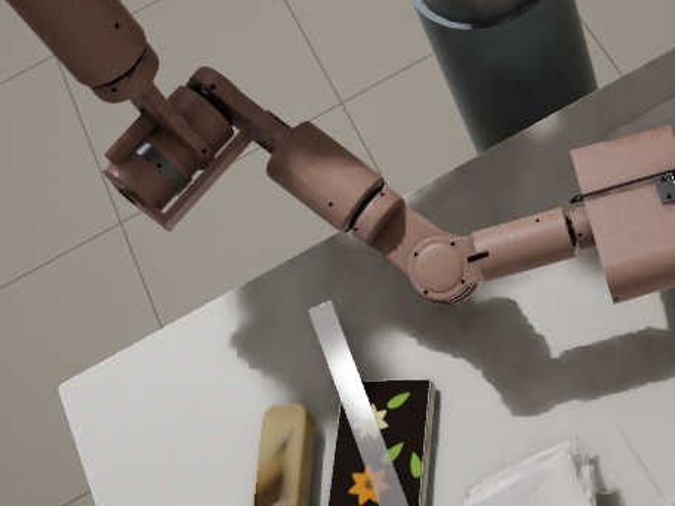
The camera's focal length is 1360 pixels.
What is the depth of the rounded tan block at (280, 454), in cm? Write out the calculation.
Physical span ≈ 5.1 cm
Edge pixels: (259, 453), (312, 458)
Apparent span = √((312 − 259)² + (458 − 453)²) = 53 px
Distance from the camera = focal length × physical span / apparent span = 1360 × 5.1 / 53 = 130.9 cm
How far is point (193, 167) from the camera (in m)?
1.269
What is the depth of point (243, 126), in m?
1.293
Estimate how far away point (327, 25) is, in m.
2.568
